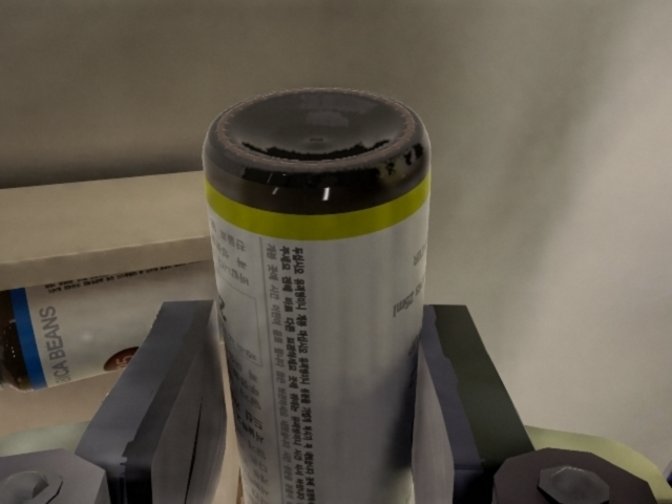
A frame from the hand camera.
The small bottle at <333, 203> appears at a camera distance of 68 millimetres.
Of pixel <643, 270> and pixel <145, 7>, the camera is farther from pixel <643, 270>.
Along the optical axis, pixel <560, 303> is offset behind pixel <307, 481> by 170 millimetres.
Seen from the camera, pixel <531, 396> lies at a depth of 293 millimetres.
